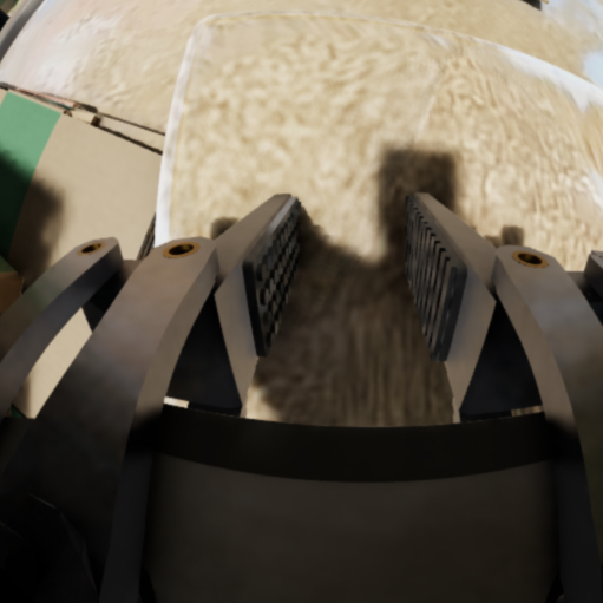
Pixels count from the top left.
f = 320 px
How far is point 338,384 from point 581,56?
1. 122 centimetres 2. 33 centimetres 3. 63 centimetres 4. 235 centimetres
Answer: 2
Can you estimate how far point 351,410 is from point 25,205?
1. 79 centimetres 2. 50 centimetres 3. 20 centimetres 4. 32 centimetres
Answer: 3
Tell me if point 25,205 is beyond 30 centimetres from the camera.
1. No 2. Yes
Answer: 1
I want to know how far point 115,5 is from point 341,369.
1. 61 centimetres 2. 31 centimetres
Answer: 2
